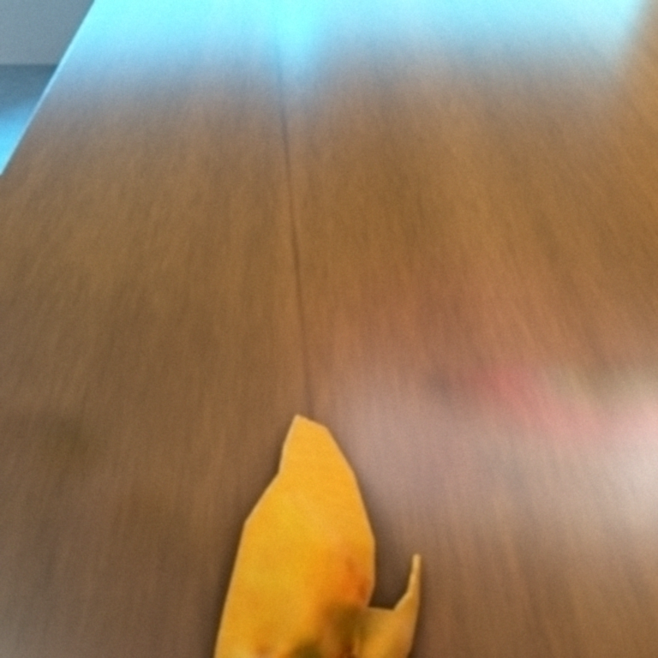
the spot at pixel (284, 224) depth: 32.8 cm
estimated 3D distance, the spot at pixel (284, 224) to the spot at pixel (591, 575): 20.0 cm
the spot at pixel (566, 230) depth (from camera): 32.7 cm
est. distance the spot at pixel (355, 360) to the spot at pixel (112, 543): 10.8 cm
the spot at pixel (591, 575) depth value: 20.6 cm
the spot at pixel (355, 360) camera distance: 26.6 cm
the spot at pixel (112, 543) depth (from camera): 21.1 cm
